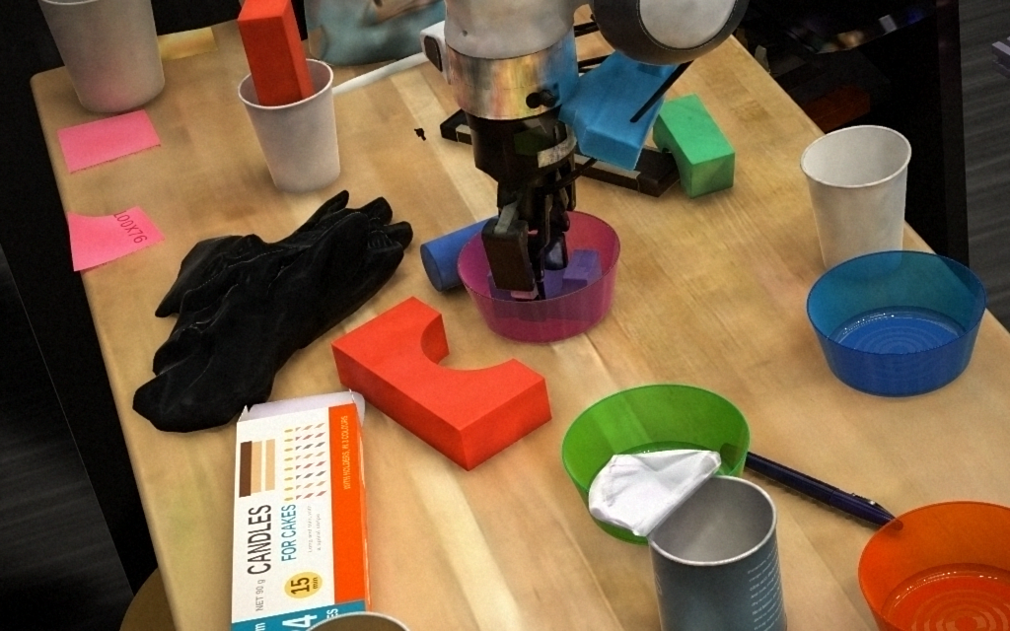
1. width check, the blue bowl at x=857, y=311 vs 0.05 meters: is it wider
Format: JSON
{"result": true}
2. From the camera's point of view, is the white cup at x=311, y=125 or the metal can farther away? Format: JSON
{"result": "white cup"}
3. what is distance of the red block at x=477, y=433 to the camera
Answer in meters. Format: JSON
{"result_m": 1.40}
